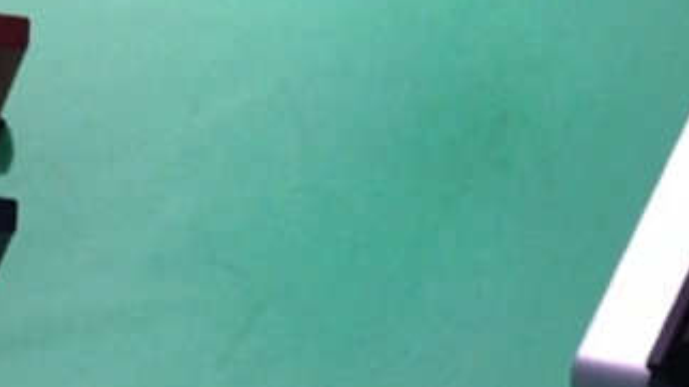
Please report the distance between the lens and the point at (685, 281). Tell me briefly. The point at (685, 281) sits about 618mm away.
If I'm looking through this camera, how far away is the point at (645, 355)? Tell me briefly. 618mm, roughly.
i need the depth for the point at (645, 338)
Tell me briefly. Depth: 620mm.
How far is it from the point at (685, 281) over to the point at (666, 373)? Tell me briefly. Close to 21mm.
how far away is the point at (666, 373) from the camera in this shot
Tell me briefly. That's 611mm.
